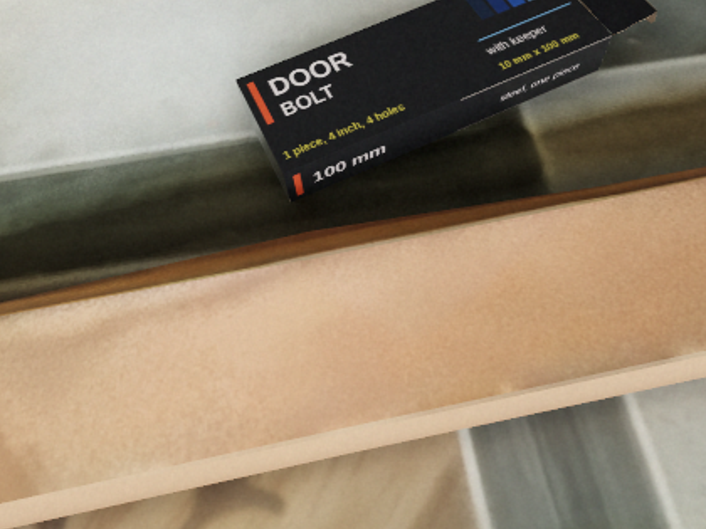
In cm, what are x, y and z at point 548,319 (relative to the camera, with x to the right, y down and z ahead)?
(5.3, 1.4, 19.1)

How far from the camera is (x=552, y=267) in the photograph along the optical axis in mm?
197

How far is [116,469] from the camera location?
7.03 inches

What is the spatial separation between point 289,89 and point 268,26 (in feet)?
0.19

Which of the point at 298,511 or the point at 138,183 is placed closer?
the point at 298,511

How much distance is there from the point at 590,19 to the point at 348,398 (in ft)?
0.56

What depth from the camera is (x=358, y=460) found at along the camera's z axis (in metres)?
0.21

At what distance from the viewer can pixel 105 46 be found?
282mm

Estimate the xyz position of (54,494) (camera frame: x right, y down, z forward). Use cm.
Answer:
(-7.7, 5.9, 17.7)

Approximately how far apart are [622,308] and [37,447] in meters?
0.16

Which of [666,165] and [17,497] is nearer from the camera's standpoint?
[17,497]

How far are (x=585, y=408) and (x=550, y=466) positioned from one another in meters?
0.02

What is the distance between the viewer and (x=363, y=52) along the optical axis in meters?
0.25

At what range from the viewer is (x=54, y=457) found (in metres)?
0.18

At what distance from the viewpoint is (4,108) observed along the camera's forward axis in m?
0.27

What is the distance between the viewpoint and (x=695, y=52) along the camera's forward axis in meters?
0.27

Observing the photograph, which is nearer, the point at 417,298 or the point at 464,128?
the point at 417,298

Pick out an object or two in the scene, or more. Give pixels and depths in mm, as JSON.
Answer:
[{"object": "black door bolt box", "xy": [532, 10], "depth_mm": 253}]
